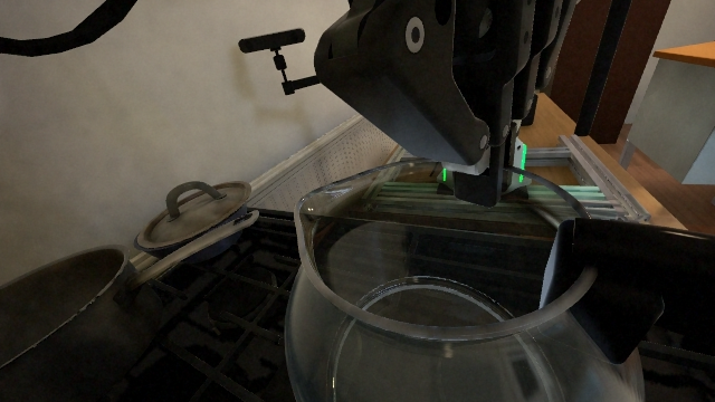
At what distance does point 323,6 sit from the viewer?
36.22 inches

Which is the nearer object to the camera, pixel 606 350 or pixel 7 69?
pixel 606 350

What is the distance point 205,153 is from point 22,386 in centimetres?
47.8

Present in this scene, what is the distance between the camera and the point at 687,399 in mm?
199

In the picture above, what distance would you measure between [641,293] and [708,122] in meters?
1.667

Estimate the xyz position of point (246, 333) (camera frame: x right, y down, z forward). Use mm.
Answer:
(-127, 151, 262)

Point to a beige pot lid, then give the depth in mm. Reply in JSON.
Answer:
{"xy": [212, 202], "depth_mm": 415}

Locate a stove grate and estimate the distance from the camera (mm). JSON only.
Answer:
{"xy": [212, 382], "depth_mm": 227}

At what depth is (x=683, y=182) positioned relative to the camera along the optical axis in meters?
1.036

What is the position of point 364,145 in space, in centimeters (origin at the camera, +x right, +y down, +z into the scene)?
(4.2, -31.8, 131.8)

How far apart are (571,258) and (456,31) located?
2.75 inches

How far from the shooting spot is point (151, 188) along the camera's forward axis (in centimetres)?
48.0

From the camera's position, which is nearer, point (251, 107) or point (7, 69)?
point (7, 69)

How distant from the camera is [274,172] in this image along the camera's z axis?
75.0 centimetres

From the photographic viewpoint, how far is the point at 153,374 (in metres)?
0.311

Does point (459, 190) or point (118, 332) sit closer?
point (459, 190)

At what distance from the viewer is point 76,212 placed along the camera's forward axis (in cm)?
39.3

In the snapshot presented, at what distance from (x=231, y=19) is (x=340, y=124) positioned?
0.557 meters

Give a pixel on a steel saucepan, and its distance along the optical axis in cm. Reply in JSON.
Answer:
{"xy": [72, 304], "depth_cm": 31.5}

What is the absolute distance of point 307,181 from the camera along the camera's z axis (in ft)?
2.965
